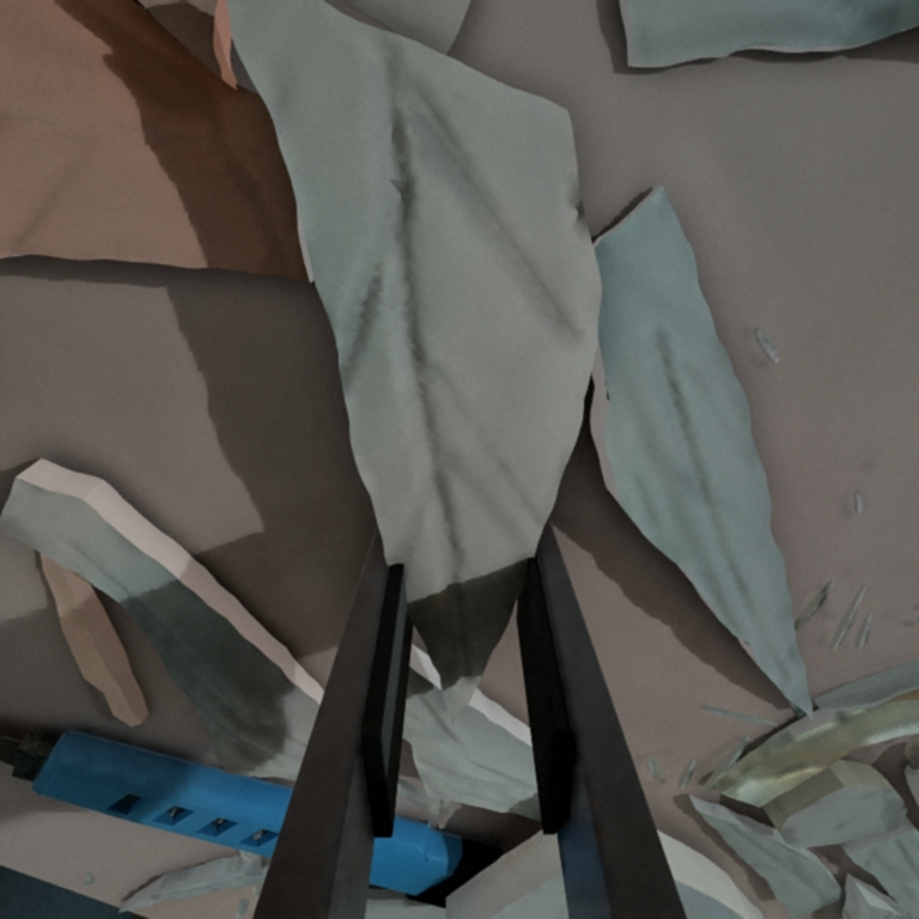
Q1. how much do i slide the jaws over and up or down so they're lined up on the curved strip at column 801, row 762
(in mm)
A1. 109 mm right and 85 mm down.

Q2. How far in front of the tool tip does the curved strip at column 801, row 762 sit along the gripper's pointing direction, ignoring sideways offset (mm)?
A2. 6 mm.

